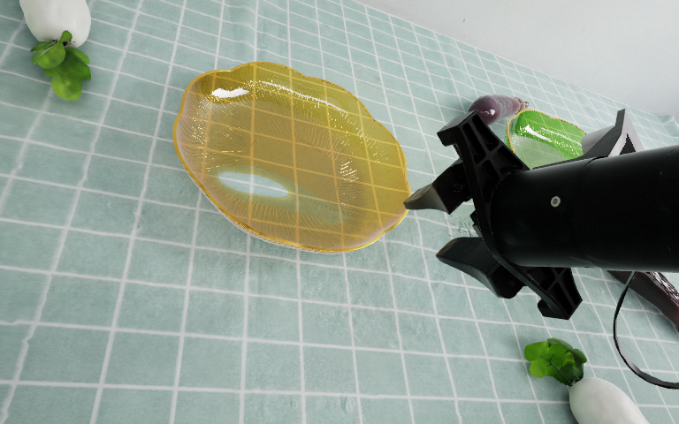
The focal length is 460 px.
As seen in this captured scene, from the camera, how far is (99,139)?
41.6cm

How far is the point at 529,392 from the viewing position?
444 millimetres

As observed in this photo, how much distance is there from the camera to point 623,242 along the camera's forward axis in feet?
0.668

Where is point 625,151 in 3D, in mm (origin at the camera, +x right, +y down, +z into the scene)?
(167, -35, 269)

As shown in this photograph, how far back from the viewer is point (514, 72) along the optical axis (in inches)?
35.14

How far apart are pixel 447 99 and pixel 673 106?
70.8 cm

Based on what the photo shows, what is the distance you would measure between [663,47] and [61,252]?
3.662ft

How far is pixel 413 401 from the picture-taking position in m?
0.388

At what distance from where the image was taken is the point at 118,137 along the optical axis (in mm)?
427

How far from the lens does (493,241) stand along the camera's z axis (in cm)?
26.7

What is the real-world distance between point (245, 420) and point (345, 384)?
86 mm

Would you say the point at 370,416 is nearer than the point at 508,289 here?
No

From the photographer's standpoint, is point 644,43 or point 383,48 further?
point 644,43

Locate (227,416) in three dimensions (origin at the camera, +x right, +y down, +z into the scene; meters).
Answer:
(-0.079, 0.144, 0.324)

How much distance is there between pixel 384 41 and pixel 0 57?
1.717 feet

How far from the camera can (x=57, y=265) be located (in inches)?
13.33

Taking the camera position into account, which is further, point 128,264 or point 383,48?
point 383,48
